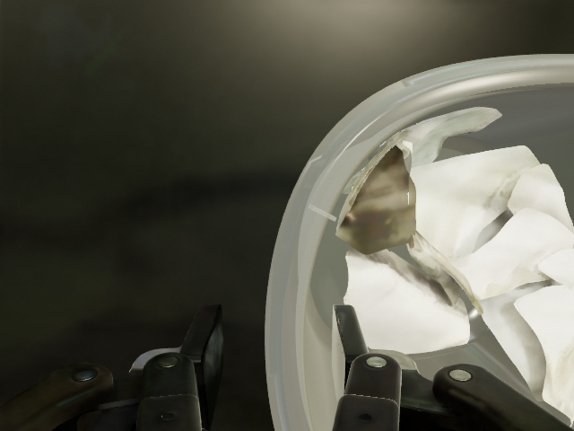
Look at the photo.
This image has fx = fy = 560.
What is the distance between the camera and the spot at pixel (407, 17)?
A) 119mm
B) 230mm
B
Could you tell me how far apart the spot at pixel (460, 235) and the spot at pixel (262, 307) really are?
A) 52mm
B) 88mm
B
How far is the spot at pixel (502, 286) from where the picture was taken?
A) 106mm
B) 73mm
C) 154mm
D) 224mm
D
